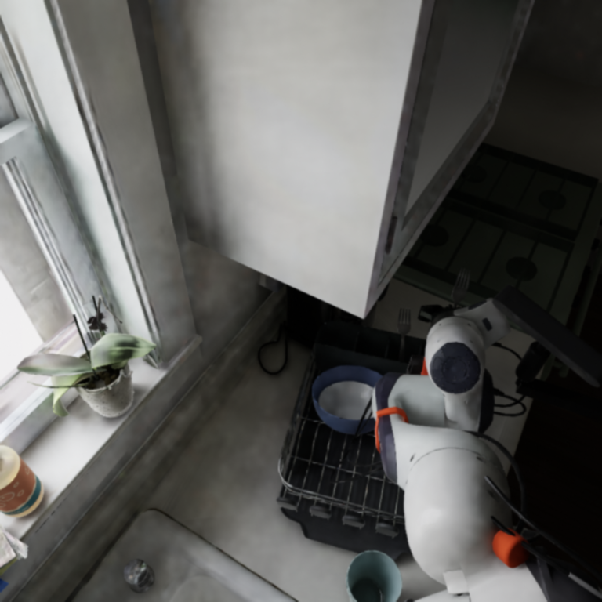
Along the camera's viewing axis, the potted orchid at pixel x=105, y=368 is 82 cm out.
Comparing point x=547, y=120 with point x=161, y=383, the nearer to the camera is point x=161, y=383.
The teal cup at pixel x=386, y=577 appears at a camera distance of 91 cm.
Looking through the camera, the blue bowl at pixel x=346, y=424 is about 102 cm away.
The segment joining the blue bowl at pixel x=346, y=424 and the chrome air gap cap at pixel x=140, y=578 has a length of 45 cm.
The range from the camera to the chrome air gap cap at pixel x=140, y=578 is 91 cm.
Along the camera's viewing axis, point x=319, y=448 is 112 cm out.
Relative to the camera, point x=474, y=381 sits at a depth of 73 cm.
